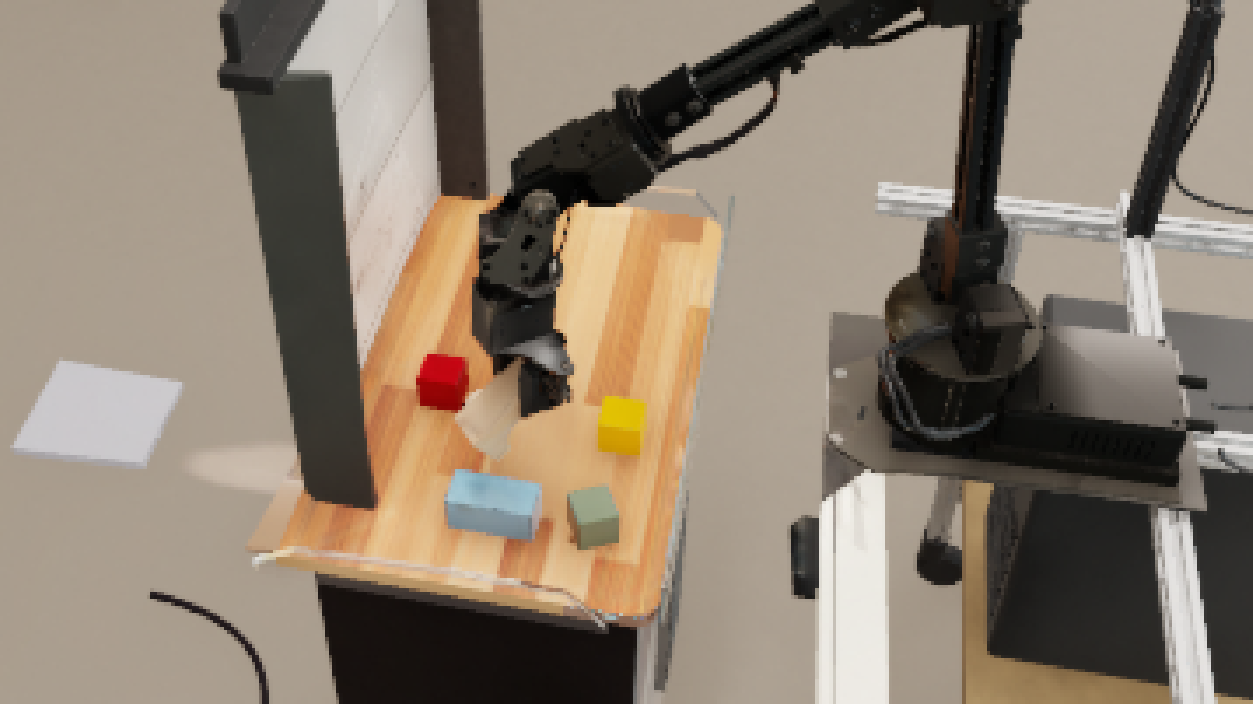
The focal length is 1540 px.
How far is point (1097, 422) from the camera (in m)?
1.008
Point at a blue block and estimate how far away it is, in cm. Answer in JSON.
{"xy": [498, 495], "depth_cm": 102.4}
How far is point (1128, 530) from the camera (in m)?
1.229
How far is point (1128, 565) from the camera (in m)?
1.255
